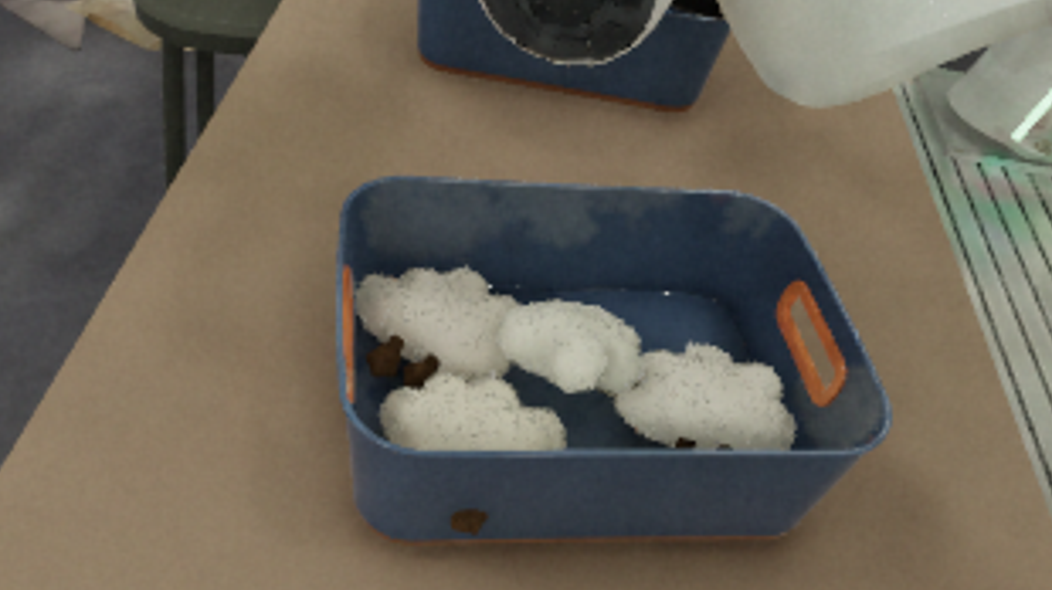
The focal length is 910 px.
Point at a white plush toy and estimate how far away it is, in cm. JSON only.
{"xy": [748, 418], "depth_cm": 50.3}
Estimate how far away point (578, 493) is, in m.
0.45
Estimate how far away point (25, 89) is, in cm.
215.4
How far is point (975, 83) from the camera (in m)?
1.07
